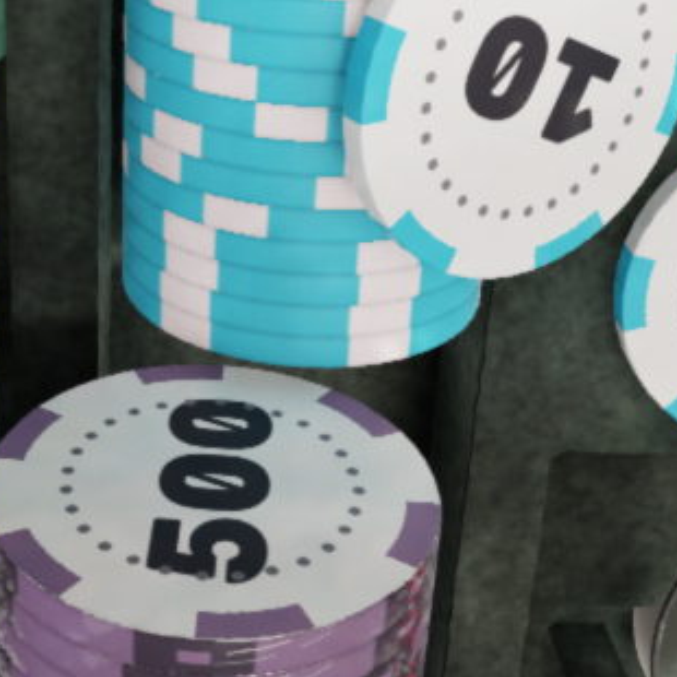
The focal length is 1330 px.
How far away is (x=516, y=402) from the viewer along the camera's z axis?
0.155 m

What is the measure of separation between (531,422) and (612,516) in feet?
0.077

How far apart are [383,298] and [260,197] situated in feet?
0.052

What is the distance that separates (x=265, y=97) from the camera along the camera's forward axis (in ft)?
0.386

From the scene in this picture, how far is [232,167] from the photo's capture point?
122mm

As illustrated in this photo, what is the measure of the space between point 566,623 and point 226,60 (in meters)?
0.112

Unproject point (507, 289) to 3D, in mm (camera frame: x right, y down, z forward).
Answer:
(18, -6, 148)

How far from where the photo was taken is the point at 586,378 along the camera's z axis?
15.4 centimetres

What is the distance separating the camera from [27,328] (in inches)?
5.71

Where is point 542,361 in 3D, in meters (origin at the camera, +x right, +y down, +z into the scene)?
(0.022, 0.002, 0.153)

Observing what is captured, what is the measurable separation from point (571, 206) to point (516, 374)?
0.089 ft

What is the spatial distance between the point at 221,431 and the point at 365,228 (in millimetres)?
23

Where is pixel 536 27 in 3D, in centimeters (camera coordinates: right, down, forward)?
(1.8, -2.8, 12.0)

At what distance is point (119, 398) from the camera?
0.414 feet

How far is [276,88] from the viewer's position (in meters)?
0.117

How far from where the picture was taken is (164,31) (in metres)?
0.120

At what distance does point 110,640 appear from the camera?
10.1cm
